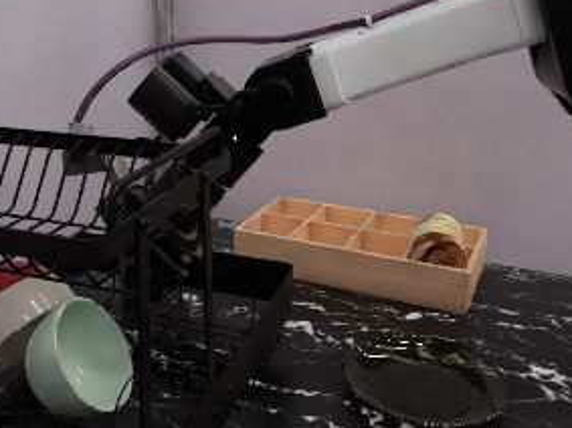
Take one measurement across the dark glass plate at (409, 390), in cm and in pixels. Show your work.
True span ≈ 15.7 cm
Edges: (341, 364), (510, 398)
Apparent span = sqrt((510 - 341)^2 + (398 - 364)^2) = 172 px
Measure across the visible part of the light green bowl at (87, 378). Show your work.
True span ≈ 9.7 cm
Edges: (62, 303), (91, 415)
Apparent span = sqrt((91 - 62)^2 + (415 - 303)^2) = 116 px
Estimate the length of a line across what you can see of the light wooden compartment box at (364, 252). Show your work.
True span ≈ 31.5 cm
Edges: (234, 231), (480, 272)
Apparent span = sqrt((480 - 234)^2 + (272 - 231)^2) = 249 px
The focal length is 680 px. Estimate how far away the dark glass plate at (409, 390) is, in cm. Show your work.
Depth = focal length * true span / apparent span = 680 * 15.7 / 172 = 62.1 cm
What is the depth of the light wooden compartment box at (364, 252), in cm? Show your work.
Depth = focal length * true span / apparent span = 680 * 31.5 / 249 = 86.0 cm
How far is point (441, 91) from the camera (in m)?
0.99
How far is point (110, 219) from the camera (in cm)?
35.4
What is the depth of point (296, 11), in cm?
105.0
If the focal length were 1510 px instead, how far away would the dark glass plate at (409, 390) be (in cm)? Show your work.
Depth = focal length * true span / apparent span = 1510 * 15.7 / 172 = 137.8 cm
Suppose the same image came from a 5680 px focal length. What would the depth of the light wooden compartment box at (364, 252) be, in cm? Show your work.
Depth = focal length * true span / apparent span = 5680 * 31.5 / 249 = 718.6 cm
